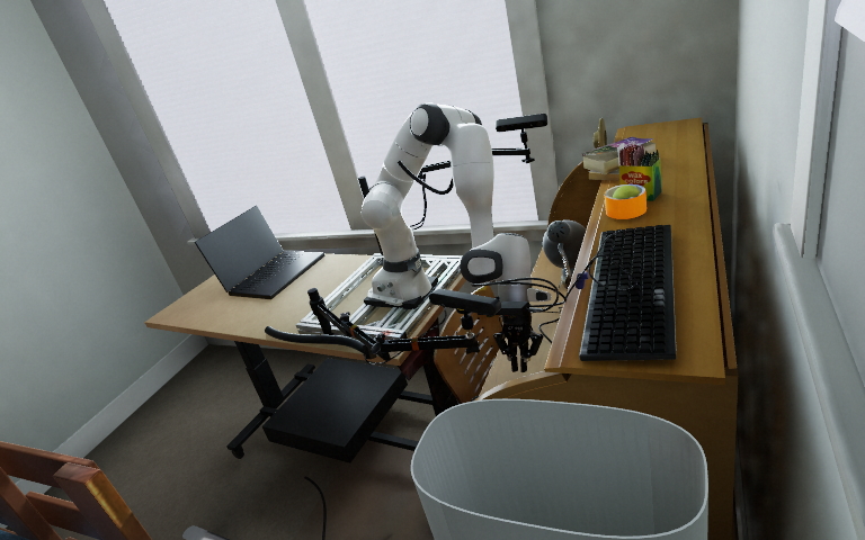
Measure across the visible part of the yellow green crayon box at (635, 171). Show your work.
True size ≈ 9.3 cm
Edges: (619, 172), (660, 171)
Size in the image = √((660 - 619)² + (172 - 171)²) = 41 px
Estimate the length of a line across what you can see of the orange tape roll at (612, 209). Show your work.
True size ≈ 8.9 cm
Edges: (605, 201), (646, 201)
Size in the image = 646 - 605 = 41 px
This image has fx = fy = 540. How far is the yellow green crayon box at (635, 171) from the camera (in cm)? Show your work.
Depth = focal length × true size / size in the image = 540 × 9.3 / 41 = 122.5 cm
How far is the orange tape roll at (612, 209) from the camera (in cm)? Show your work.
Depth = focal length × true size / size in the image = 540 × 8.9 / 41 = 117.2 cm
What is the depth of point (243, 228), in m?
2.344
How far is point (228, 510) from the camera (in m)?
2.281
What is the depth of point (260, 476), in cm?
240.9
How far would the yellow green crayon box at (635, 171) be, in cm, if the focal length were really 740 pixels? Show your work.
Depth = focal length × true size / size in the image = 740 × 9.3 / 41 = 167.9 cm
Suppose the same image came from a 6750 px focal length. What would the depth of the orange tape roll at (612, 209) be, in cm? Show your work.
Depth = focal length × true size / size in the image = 6750 × 8.9 / 41 = 1465.2 cm
